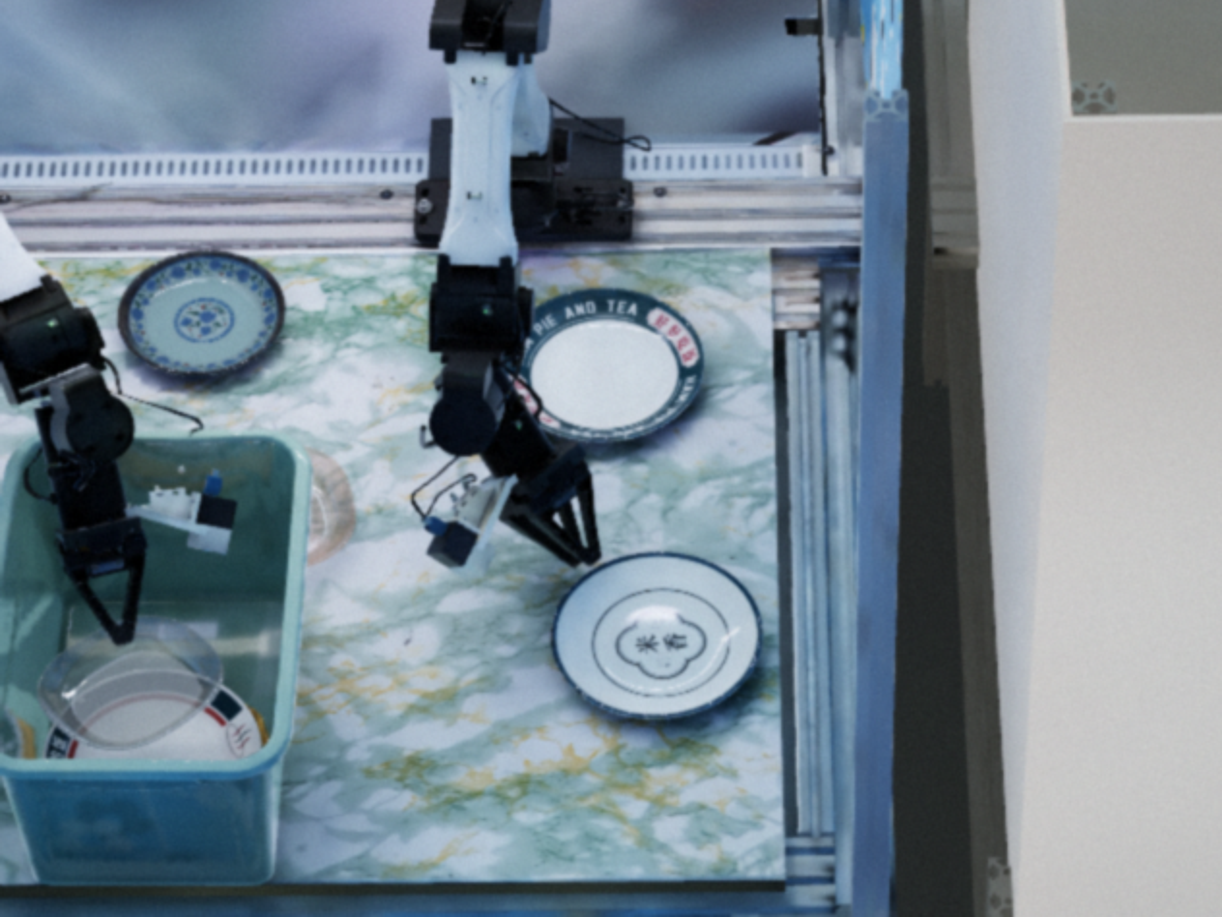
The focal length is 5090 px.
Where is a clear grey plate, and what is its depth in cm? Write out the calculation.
Pixel: (115, 699)
Endpoints: (62, 729), (201, 636)
Apparent size = √((201 - 62)² + (729 - 636)²) = 167 px
Physical size ≈ 13.9 cm
Depth = focal length · physical size / apparent size = 5090 · 13.9 / 167 = 423.7 cm
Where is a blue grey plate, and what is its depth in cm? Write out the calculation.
Pixel: (200, 289)
Endpoints: (118, 312), (285, 312)
Apparent size = 285 - 118 = 167 px
Physical size ≈ 15.1 cm
Depth = focal length · physical size / apparent size = 5090 · 15.1 / 167 = 460.2 cm
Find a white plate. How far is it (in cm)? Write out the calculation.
Pixel: (613, 631)
Endpoints: (551, 635), (763, 635)
Apparent size = 763 - 551 = 212 px
Physical size ≈ 18.1 cm
Depth = focal length · physical size / apparent size = 5090 · 18.1 / 212 = 434.6 cm
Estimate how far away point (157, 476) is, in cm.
428.0
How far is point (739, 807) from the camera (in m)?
4.236
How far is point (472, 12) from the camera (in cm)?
429.6
